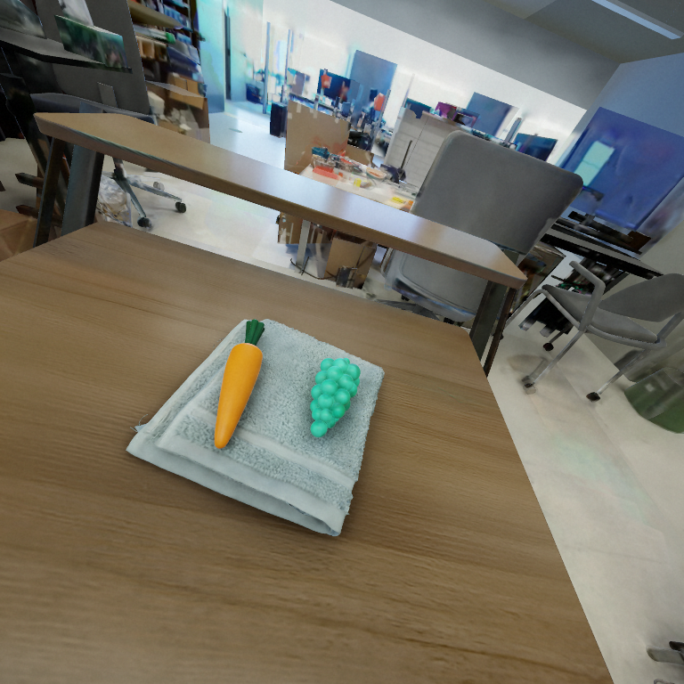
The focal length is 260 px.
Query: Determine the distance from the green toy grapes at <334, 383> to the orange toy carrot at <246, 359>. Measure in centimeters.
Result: 8.2
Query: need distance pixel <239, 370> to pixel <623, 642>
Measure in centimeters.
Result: 143.0
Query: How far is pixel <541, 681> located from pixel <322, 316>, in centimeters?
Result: 37.5
